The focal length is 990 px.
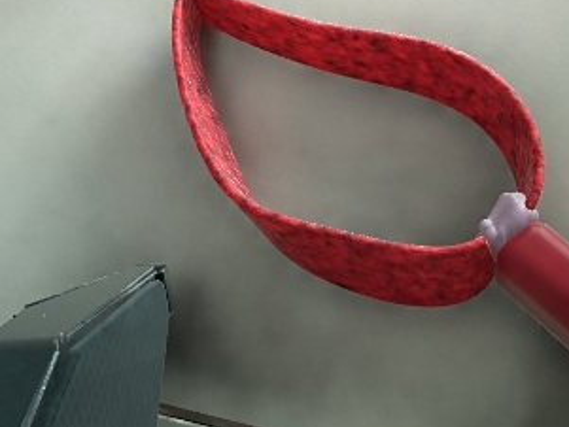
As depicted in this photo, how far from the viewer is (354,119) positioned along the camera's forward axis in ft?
0.397

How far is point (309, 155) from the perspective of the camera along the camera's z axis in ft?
0.392

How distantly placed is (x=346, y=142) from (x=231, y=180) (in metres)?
0.016

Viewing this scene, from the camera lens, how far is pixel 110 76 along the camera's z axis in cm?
12.8

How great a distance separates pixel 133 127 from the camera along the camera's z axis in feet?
0.407

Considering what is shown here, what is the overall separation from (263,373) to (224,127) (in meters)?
0.032

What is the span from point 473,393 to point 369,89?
40 mm

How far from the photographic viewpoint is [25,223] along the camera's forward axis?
0.120m

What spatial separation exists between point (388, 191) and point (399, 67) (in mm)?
15

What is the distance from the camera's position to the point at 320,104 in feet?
0.402

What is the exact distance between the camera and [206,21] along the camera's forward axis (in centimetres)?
12.9

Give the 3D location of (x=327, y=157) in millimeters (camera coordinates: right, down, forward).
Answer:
(5, -7, 119)

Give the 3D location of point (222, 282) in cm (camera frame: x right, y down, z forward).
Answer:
(-0.7, 0.8, 11.3)

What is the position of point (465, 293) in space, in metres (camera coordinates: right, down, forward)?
(0.020, 0.009, 0.107)

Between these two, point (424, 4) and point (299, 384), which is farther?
point (424, 4)

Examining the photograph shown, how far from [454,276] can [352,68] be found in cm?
3.1

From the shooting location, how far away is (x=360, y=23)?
127mm

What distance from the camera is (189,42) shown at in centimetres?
12.3

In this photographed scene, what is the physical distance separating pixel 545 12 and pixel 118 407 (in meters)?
0.075
